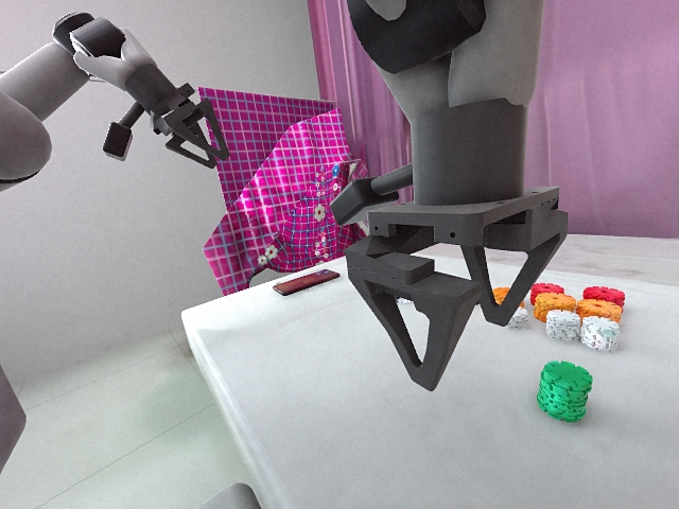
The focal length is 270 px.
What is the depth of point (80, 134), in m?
1.332
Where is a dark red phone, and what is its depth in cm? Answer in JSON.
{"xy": [321, 275], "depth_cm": 72.2}
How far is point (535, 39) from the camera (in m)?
0.109
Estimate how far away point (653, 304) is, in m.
0.404
